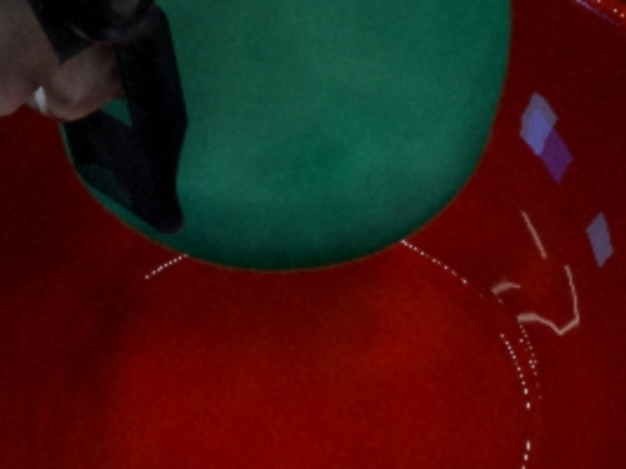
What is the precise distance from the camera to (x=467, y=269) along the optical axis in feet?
1.052

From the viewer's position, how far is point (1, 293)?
0.309m

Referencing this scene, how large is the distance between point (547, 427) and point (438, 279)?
0.132 ft

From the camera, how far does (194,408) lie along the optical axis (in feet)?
0.996

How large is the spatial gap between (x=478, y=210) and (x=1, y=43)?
152 millimetres

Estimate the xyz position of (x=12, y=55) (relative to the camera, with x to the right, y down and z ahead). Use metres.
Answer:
(-0.033, -0.020, 0.186)

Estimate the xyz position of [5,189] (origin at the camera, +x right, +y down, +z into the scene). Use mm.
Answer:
(-56, -8, 313)

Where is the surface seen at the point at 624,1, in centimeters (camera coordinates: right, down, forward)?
(5.3, -4.0, 29.8)

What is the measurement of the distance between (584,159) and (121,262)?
8.8cm

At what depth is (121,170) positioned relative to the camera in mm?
233

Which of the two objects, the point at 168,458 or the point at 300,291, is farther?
the point at 300,291

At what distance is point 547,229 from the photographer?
312 mm

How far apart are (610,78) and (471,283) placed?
1.84 inches

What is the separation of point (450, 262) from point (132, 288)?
0.060 meters

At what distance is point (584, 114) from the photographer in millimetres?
306

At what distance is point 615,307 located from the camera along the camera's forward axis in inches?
11.67

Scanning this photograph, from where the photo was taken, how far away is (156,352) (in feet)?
1.028

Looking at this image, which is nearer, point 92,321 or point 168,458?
point 168,458

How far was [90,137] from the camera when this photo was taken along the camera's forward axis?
0.768ft
